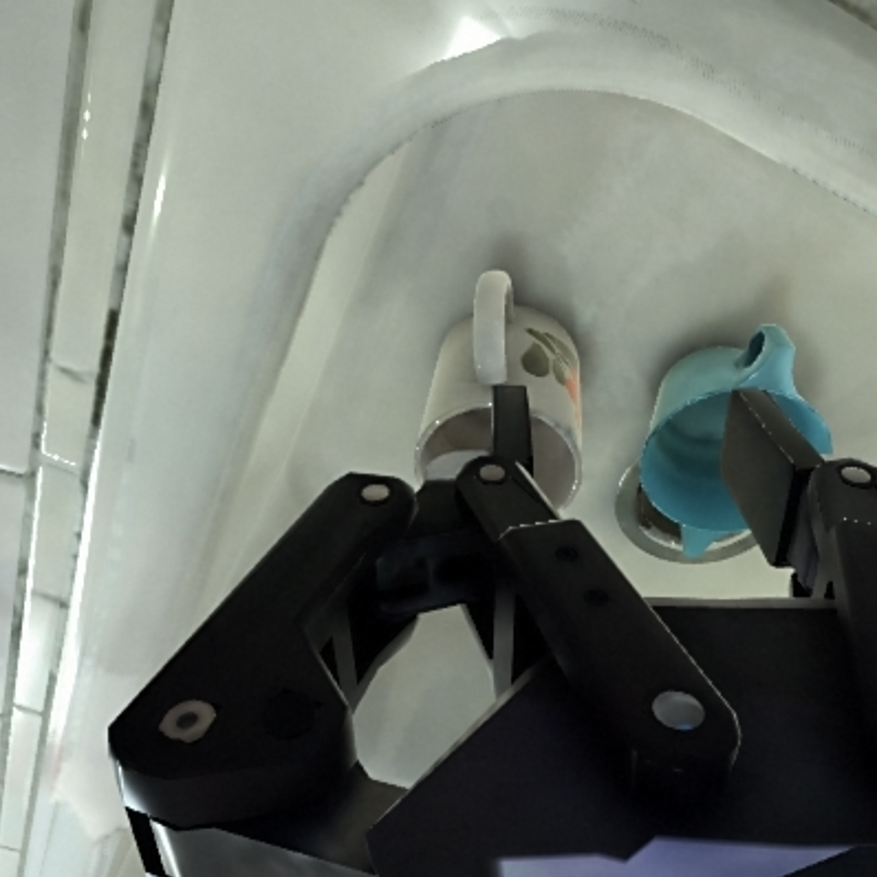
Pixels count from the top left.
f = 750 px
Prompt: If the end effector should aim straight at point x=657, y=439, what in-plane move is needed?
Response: 7.0 centimeters right and 11.9 centimeters down

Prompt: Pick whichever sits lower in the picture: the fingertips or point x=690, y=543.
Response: point x=690, y=543

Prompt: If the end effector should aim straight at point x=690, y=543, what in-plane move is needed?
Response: 8.8 centimeters right and 17.0 centimeters down

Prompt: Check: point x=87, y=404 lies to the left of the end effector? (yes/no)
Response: yes

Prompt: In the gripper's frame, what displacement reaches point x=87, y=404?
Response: 14.8 centimeters left, 1.7 centimeters down and 5.5 centimeters forward

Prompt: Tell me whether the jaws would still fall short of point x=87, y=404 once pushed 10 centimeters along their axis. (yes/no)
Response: no

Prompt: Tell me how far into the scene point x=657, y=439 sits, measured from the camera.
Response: approx. 43.6 centimeters

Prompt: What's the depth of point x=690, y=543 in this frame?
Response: approx. 43.1 centimeters

